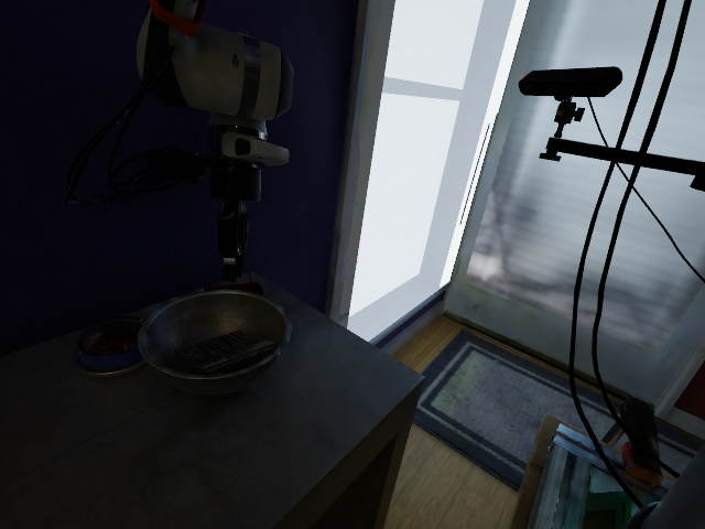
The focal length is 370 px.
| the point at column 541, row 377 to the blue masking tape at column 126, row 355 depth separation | 125.6 centimeters |
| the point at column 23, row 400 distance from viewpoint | 46.0 centimeters |
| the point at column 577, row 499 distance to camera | 36.6 centimeters |
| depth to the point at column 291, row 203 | 89.7 centimeters |
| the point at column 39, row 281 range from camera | 54.5 centimeters |
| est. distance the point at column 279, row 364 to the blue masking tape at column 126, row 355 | 21.0 centimeters |
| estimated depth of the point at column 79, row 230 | 56.2 centimeters |
